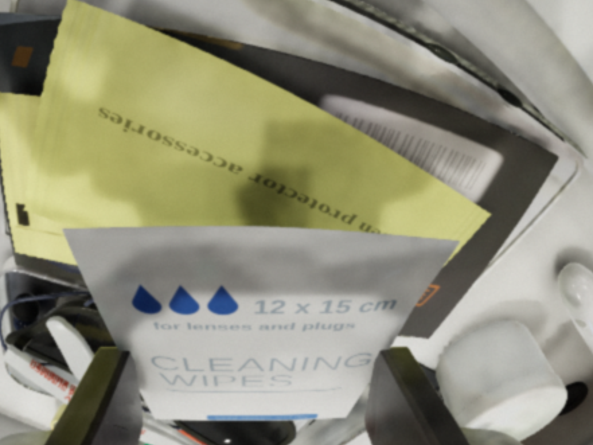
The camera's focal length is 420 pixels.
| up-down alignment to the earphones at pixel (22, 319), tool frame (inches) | down: 0.7 |
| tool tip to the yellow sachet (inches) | 3.2 |
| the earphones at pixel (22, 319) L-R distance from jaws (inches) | left: 3.5 |
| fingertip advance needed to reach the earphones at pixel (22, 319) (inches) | 2.3 |
